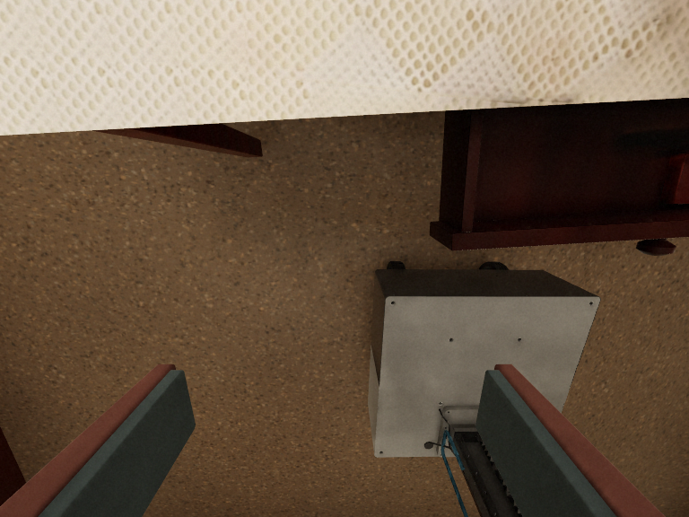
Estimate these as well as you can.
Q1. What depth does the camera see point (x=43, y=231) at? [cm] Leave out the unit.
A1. 96.8

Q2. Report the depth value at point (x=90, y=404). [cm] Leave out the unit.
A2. 121.9

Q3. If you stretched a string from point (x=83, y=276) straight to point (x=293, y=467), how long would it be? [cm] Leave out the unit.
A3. 131.9

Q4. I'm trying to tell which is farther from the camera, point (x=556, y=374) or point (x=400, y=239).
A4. point (x=400, y=239)

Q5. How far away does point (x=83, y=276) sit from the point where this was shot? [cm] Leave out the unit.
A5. 102.5

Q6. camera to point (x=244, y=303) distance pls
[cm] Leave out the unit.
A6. 107.9

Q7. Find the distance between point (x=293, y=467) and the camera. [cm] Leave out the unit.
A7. 137.8

